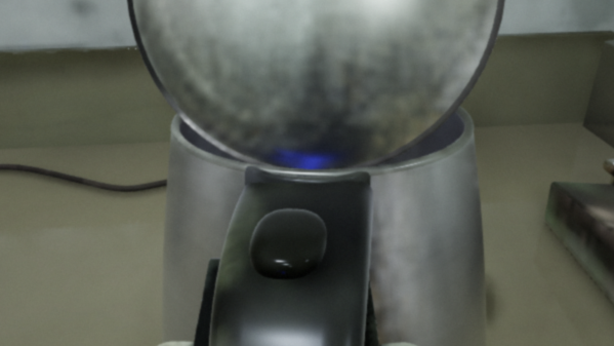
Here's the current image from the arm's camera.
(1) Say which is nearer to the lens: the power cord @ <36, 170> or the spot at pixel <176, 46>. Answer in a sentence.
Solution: Between the power cord @ <36, 170> and the spot at pixel <176, 46>, the one closer to the camera is the spot at pixel <176, 46>.
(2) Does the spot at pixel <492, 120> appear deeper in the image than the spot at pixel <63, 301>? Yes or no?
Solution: Yes.
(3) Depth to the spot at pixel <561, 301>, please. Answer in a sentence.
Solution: Along the camera's viewing axis, the spot at pixel <561, 301> is 15.3 inches out.
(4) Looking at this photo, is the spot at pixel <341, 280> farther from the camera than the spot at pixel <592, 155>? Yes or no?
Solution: No.
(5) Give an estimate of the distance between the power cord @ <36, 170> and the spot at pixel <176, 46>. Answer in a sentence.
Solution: The spot at pixel <176, 46> lies at a distance from the power cord @ <36, 170> of about 18.3 inches.
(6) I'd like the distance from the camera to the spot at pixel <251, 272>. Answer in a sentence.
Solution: From the viewpoint of this photo, the spot at pixel <251, 272> is 4.4 inches away.
